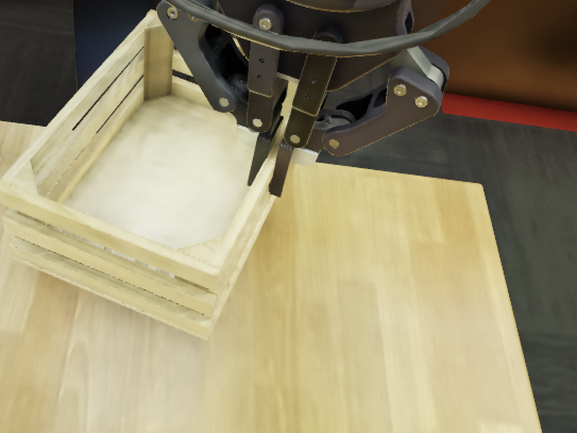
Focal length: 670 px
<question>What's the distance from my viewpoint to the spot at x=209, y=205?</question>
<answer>0.38 metres</answer>
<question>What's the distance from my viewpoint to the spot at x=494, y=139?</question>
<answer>1.69 metres</answer>
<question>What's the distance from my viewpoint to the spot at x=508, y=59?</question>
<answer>1.68 metres</answer>
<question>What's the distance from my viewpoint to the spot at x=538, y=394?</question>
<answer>1.28 metres</answer>
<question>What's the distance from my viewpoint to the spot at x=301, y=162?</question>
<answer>0.33 metres</answer>
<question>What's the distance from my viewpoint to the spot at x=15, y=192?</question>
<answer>0.30 metres</answer>
